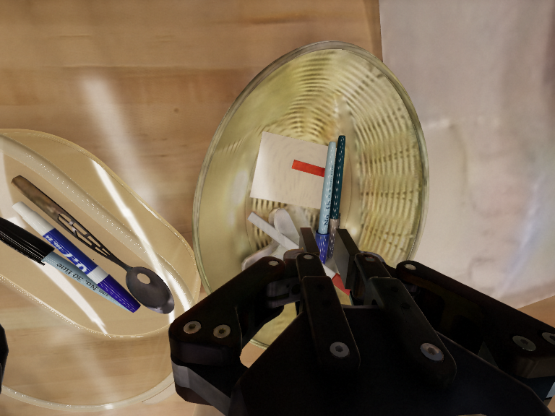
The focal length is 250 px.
**Range to the light blue marker at [66, 269], in inches? Answer in JSON.**
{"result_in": 8.9}

**Would you say the flat beige square at [300, 167] sits under 4 in away from the camera? Answer in JSON.**
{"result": false}

**Tell me how far into the scene the light blue pen at [322, 239] sits, measured from the camera. Report lengths in inches. Answer in JSON.**
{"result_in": 9.4}

**The dark metal utensil at [163, 299]: more than 7 in from the lens or not? Answer in JSON.**
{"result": true}

**What's the distance to the blue white marker at [102, 278] from the camera position, in inches? Answer in JSON.**
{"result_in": 9.2}

**How far away does the spot at [423, 248] sit from the point where this was shot, in inches? Answer in JSON.**
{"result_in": 10.9}

**Tell me how far into the scene the spot at [392, 9] sits, measured from the camera. Report lengths in inches. Answer in JSON.**
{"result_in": 7.8}

**Any idea how far the light blue pen at [322, 239] is from the flat beige square at [300, 167], in inches? Answer in JSON.**
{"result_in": 2.8}

